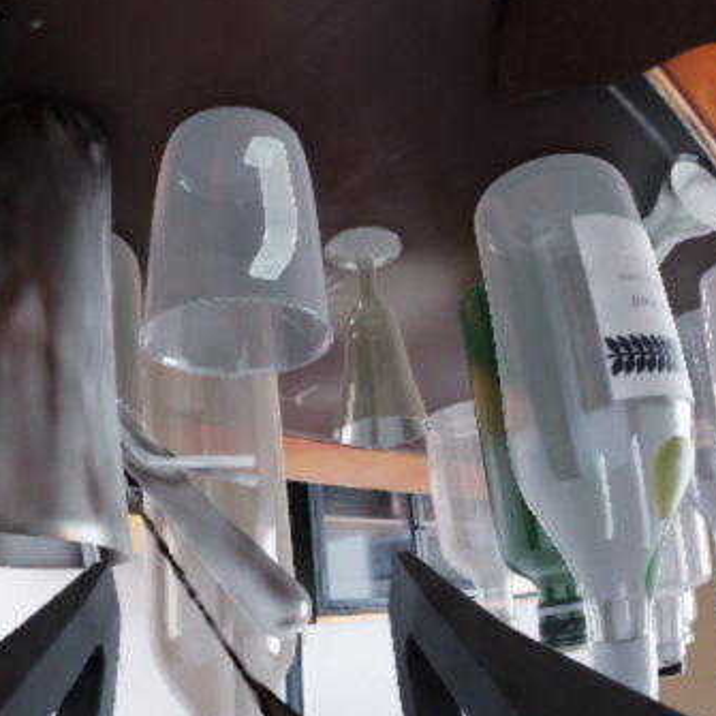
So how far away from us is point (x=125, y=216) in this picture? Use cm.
30.8 centimetres or so.
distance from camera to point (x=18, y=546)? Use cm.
I'd estimate 22.1 centimetres.
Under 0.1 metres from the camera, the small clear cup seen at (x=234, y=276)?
No
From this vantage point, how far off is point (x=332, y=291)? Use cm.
Close to 40.5 centimetres.
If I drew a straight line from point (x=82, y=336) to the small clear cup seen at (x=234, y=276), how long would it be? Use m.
I get 0.052 metres.
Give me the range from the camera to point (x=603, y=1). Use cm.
About 19.9 centimetres.
